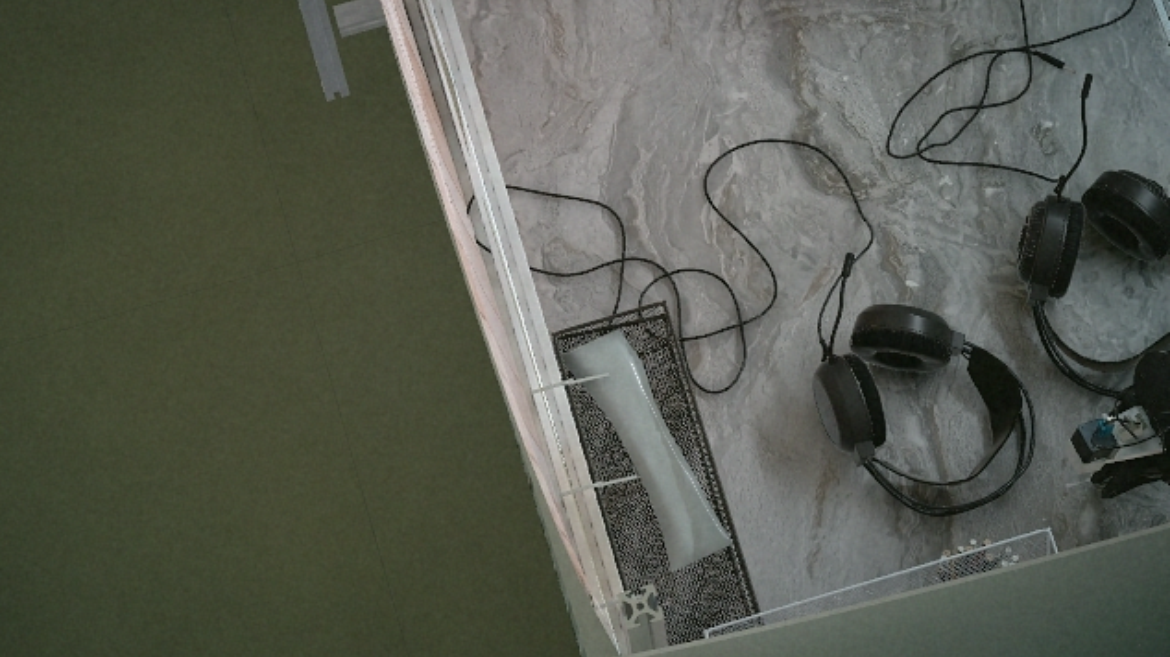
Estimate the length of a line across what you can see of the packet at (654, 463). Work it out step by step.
Physical size ≈ 23.2 cm
Opposite edges: (591, 341), (703, 556)
Size in pixels = √((703 - 591)² + (556 - 341)²) = 242 px
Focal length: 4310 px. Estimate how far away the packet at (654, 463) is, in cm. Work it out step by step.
Distance from the camera = focal length · physical size / size in pixels = 4310 · 23.2 / 242 = 413.2 cm
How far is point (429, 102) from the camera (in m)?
4.459
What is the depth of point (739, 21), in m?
4.529
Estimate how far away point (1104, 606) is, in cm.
349.6
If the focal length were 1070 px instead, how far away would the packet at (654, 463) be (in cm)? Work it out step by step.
Distance from the camera = focal length · physical size / size in pixels = 1070 · 23.2 / 242 = 102.6 cm
